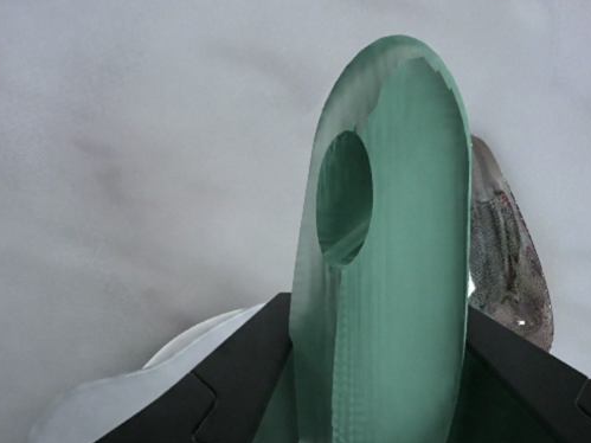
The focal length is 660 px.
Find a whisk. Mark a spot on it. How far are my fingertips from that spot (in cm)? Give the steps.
Where the fingertips would meet: pixel (353, 323), depth ≈ 11.2 cm
Whisk: pixel (384, 338), depth ≈ 7.4 cm
Ahead = object depth - fingertip depth = 7.4 - 11.2 = -3.8 cm
Right of the fingertips ≈ 0.0 cm
Down from the fingertips ≈ -0.5 cm
Distance = √(ahead² + right² + down²) = √((-3.8)² + 0.0² + (-0.5)²) = 3.8 cm
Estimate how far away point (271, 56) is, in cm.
40.6
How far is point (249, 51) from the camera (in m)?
0.399
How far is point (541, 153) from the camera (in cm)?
51.4
